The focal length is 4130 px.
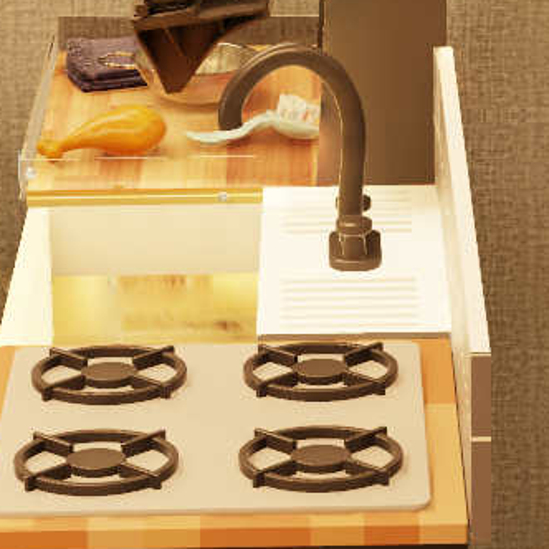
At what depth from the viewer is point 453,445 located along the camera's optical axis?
2.311 m

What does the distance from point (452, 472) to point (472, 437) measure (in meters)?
0.094

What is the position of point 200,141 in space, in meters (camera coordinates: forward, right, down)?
(2.897, -0.052, -0.093)

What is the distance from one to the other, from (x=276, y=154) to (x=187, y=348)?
0.440 meters

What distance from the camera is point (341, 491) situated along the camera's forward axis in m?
2.231

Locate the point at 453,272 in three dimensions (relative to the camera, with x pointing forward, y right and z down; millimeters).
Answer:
(2452, 107, -1)

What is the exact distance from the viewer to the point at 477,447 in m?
2.182

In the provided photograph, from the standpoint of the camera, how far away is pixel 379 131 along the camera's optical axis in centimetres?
279.7

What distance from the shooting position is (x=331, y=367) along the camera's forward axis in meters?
2.410

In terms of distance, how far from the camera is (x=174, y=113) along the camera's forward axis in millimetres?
2997

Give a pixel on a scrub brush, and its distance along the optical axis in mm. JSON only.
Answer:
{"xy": [283, 121], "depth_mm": 2904}

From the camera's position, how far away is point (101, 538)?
2199 mm

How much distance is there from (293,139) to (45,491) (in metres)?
0.729

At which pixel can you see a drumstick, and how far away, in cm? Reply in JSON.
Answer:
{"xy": [124, 123], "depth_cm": 287.4}

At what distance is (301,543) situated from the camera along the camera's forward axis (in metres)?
2.199
